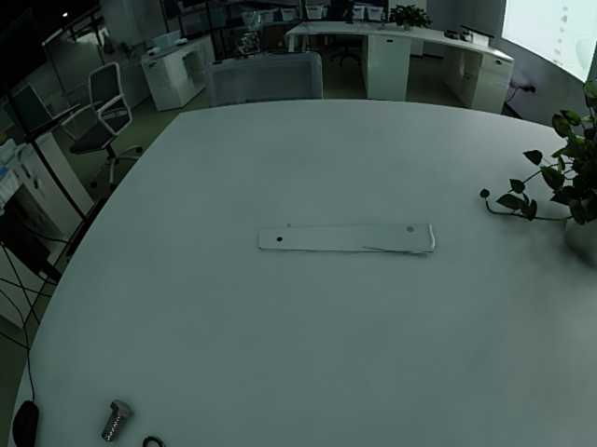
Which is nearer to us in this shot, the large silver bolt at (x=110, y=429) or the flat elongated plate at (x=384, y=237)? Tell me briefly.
The large silver bolt, it seems.
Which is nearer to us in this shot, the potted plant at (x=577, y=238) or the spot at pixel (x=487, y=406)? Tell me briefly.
The spot at pixel (x=487, y=406), it seems.
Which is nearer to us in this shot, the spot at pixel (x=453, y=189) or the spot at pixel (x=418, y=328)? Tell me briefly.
The spot at pixel (x=418, y=328), it seems.
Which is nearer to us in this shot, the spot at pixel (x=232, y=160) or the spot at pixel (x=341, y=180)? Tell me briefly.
The spot at pixel (x=341, y=180), it seems.
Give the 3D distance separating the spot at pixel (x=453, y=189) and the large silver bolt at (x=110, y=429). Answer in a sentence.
That's roughly 72.3 centimeters.
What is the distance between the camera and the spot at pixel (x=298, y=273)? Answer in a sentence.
Its depth is about 39.0 centimeters.
